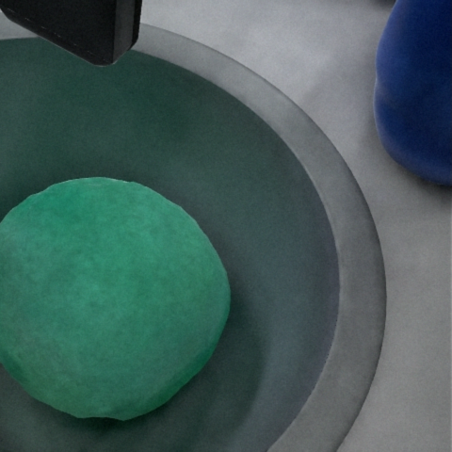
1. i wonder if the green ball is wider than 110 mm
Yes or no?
No.
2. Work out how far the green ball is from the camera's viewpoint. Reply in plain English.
It's 276 mm away.
